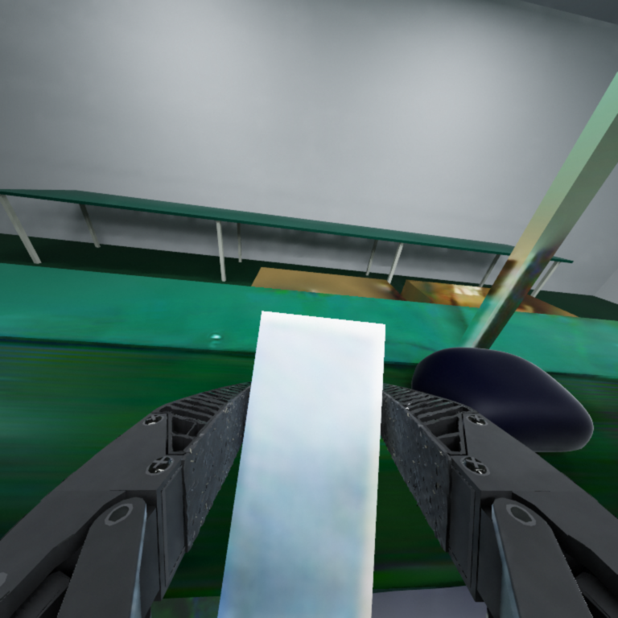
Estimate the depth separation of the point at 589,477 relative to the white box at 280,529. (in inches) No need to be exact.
My estimate is 10 in.

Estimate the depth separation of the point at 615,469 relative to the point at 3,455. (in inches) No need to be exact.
My estimate is 3 in.

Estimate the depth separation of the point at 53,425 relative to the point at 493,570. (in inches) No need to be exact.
My estimate is 10 in.

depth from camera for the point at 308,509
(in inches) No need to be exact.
The point at 308,509 sits about 3 in away.

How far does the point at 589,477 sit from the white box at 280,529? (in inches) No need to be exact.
Around 22 in.

